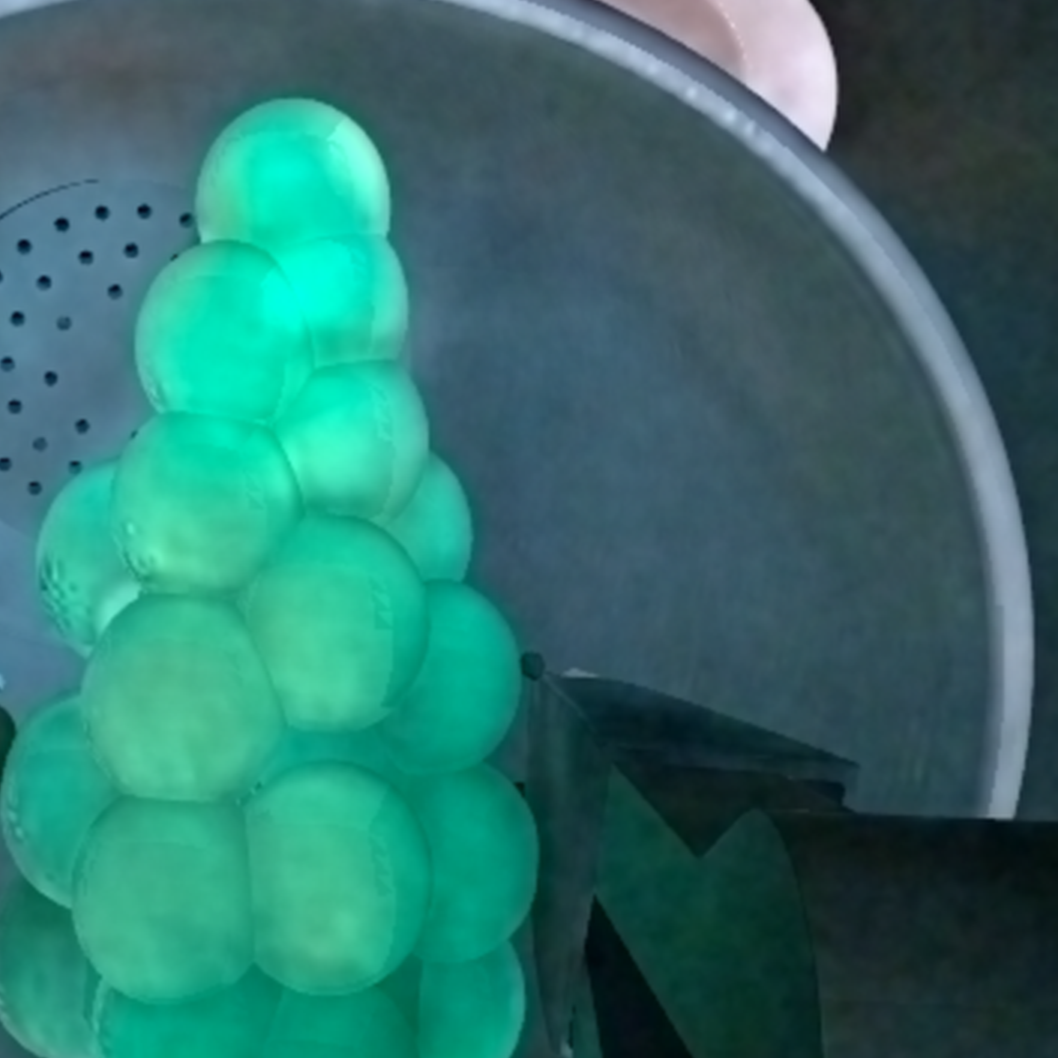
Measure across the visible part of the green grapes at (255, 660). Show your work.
Real size ≈ 3.4 cm
Edges: (66, 643), (520, 686)
Apparent size = √((520 − 66)² + (686 − 643)²) = 456 px
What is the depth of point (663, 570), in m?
0.215
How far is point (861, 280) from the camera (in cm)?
14.8
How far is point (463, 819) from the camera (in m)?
0.144
